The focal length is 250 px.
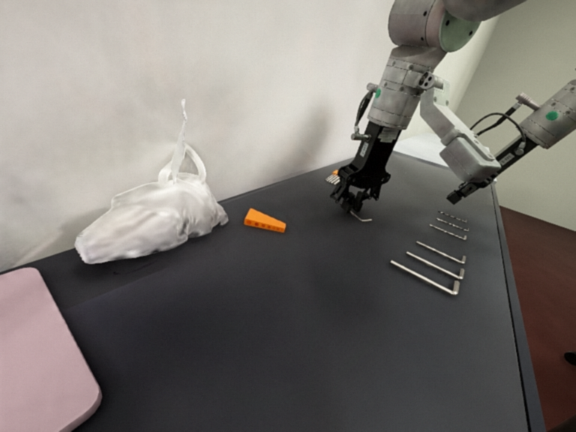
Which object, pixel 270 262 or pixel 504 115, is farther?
pixel 504 115

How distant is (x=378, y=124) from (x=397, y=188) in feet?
0.994

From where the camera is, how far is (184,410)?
0.152 metres

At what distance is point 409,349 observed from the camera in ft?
0.711

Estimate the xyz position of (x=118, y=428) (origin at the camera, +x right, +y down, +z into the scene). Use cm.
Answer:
(-9.7, 12.1, 14.0)

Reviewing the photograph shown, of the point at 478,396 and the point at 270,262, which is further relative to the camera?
the point at 270,262

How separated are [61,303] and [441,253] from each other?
17.28 inches

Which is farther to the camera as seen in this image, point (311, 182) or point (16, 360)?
point (311, 182)

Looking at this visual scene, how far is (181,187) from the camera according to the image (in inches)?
10.24

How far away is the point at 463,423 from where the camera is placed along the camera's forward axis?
0.569ft

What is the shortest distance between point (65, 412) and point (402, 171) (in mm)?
806

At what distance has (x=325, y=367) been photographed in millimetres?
190

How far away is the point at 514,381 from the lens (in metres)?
0.208

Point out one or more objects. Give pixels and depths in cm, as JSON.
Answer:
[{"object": "hex key holder", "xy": [259, 220], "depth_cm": 34.1}, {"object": "white plastic bag", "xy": [165, 206], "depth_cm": 23.9}]

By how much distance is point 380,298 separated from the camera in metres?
0.266

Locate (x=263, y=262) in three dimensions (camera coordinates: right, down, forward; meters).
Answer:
(-0.028, 0.054, 0.282)

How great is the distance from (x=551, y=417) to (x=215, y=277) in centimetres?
143.7

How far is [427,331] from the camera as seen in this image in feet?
0.779
